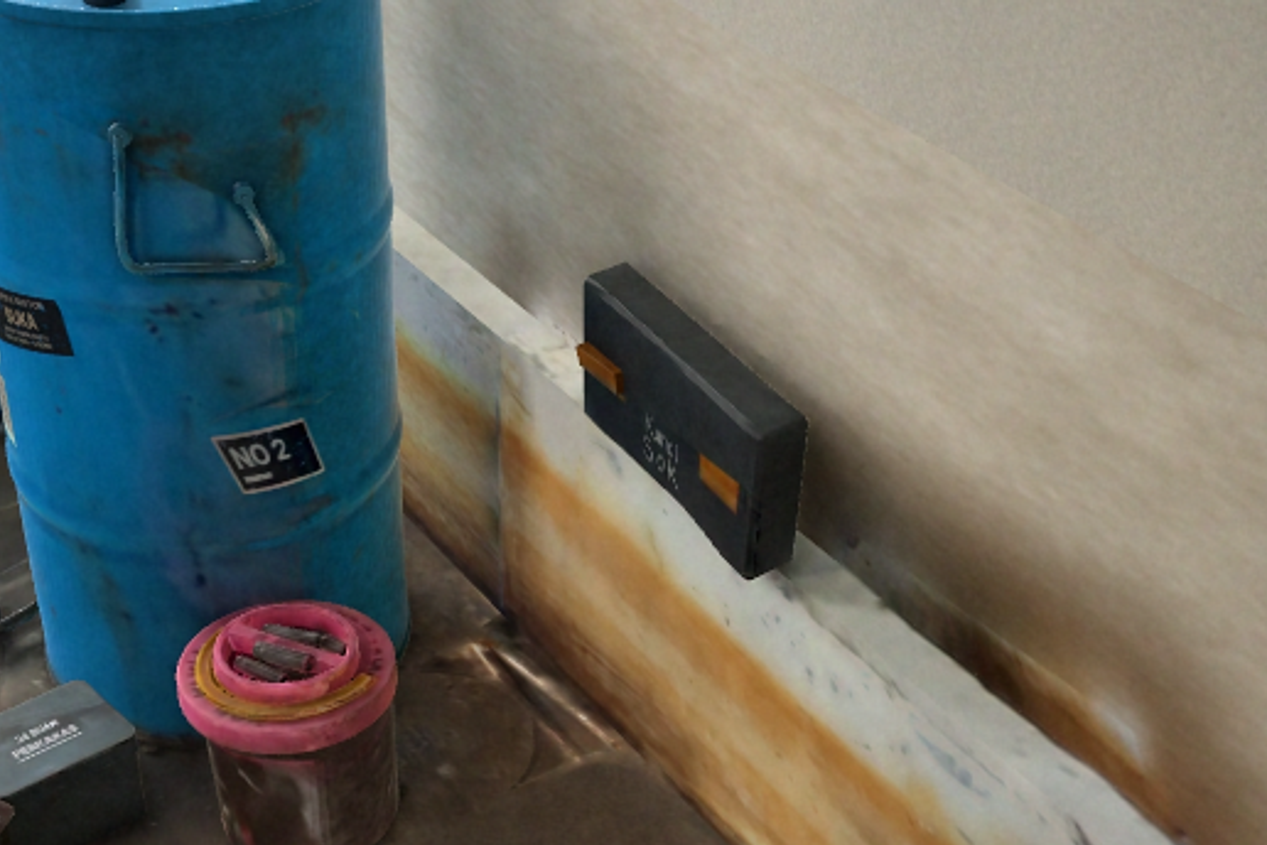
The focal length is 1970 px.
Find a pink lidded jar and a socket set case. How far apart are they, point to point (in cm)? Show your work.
Pink lidded jar: pixel (354, 814), depth: about 134.4 cm
Socket set case: pixel (674, 421), depth: about 123.7 cm
Difference across the image: about 34.3 cm
Depth difference = 134.4 - 123.7 = 10.7 cm
Total distance = sqrt(difference across the image^2 + depth difference^2) = sqrt(34.3^2 + 10.7^2) = 35.9 cm
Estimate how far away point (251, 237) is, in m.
1.244
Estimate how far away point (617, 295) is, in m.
1.274
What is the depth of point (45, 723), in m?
1.361
